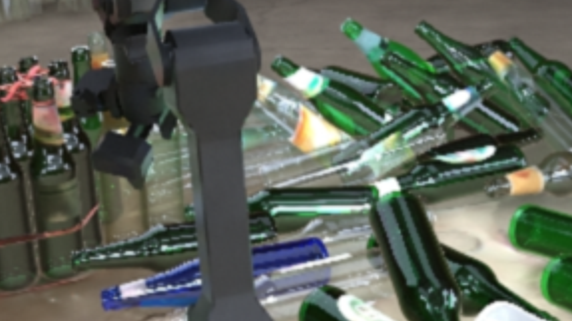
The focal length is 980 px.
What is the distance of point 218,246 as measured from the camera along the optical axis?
81.9 cm

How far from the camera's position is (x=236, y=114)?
79.7 centimetres

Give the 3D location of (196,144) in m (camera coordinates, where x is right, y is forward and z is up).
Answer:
(-0.073, 0.797, 0.013)

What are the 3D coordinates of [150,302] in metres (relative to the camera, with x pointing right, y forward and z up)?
(-0.158, 1.140, -0.165)

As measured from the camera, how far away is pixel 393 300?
1187mm

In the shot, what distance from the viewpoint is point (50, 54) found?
2466mm

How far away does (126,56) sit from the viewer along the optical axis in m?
1.04

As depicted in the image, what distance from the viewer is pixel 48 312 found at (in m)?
1.18

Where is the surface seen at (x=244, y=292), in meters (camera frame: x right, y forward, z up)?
(-0.036, 0.836, -0.111)

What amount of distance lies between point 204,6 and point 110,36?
0.24m

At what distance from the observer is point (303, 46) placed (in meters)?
2.42

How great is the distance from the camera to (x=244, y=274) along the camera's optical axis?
833 millimetres

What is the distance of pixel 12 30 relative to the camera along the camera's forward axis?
2.78m

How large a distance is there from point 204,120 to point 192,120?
1.0cm
